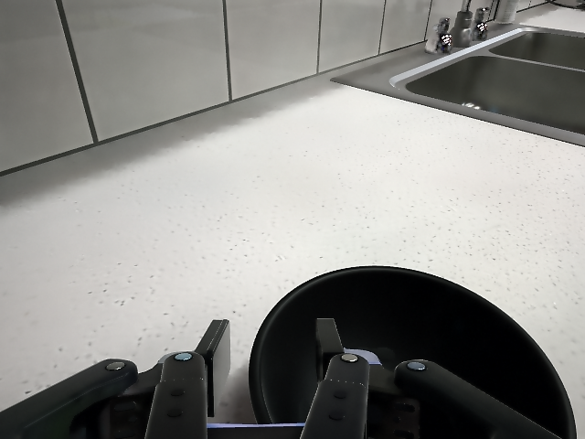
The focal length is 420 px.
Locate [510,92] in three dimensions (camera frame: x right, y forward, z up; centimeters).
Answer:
(46.9, 89.9, 27.2)

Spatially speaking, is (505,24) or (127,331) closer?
(127,331)

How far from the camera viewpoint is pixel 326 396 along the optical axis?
0.096 meters

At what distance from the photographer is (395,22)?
0.856 meters

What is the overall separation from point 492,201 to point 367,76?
400mm

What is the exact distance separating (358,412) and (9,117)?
0.440 m

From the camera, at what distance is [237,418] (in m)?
0.212

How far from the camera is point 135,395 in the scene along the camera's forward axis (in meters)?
0.117

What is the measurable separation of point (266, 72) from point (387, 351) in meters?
0.511

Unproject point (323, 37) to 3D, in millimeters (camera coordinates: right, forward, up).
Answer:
(51, 702, 305)

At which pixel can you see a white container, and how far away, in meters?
[509,6], 1.163 meters

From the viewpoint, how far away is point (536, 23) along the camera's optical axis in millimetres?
1245

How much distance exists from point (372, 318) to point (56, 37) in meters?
0.395

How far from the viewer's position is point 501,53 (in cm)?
102.4

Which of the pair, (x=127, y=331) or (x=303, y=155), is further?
(x=303, y=155)

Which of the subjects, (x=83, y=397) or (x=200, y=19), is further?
(x=200, y=19)

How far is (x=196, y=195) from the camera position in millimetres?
391

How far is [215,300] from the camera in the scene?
28.0cm
